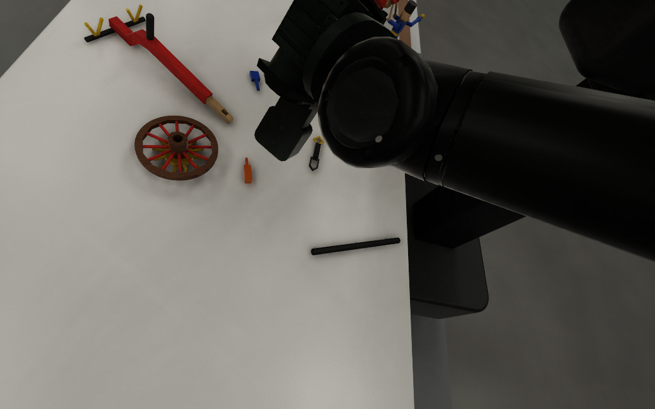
The camera is separated from the wheel seen at 178,154 by forty centimetres.
As far as I can tell, the red bent bar seen at 186,80 is forty-six centimetres from the camera.
From the lens, the blue drummer seen at 412,5 is about forty-six centimetres away.
For the spot at 503,186 versus the spot at 130,294, closer to the camera is the spot at 503,186.
